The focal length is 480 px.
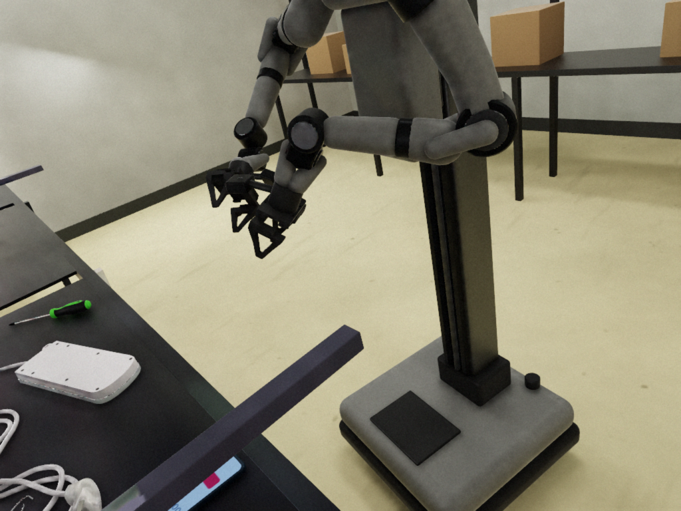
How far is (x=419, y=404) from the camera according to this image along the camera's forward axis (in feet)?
4.35

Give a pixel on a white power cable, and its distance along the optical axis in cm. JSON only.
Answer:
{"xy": [84, 494], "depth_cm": 61.4}

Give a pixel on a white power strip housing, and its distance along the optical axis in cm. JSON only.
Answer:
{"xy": [91, 364], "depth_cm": 86.2}

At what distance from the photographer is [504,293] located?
203.3 cm

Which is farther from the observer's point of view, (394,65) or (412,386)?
(412,386)

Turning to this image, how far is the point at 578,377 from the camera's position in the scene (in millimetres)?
1565

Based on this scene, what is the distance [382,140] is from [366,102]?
8.31 inches

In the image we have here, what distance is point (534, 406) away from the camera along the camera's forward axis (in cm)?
125.2

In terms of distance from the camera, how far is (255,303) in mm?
2374

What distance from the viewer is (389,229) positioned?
9.116 ft

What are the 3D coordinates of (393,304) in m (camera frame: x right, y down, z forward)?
(0.234, 0.217, 2.129)

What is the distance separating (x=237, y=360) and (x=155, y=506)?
180.9 cm

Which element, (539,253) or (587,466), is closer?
(587,466)

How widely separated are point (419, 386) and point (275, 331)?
0.90m

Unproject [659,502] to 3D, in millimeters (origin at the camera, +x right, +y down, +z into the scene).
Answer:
(783, 607, 1179)

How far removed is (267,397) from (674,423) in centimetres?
149.8

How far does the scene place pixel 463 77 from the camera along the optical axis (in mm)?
669

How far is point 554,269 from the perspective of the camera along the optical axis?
2111mm

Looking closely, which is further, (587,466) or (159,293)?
(159,293)
